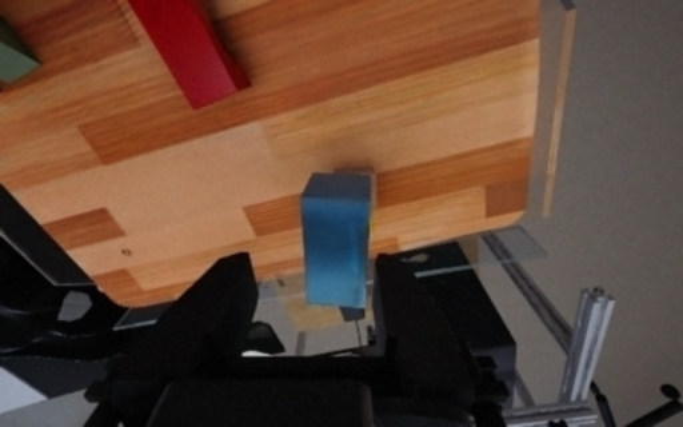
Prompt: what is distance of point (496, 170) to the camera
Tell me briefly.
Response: Somewhere near 0.214m.

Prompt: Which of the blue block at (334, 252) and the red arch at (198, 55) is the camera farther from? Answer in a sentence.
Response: My answer is the red arch.

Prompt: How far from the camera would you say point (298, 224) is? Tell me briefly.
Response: 0.240m or so.

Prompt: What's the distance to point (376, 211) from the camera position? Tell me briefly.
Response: Around 0.233m.

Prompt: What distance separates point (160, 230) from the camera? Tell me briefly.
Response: Depth: 0.244m.

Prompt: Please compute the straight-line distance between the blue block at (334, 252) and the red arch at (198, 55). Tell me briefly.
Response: Roughly 0.127m.

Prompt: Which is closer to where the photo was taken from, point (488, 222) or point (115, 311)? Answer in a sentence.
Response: Point (488, 222) is the nearer one.

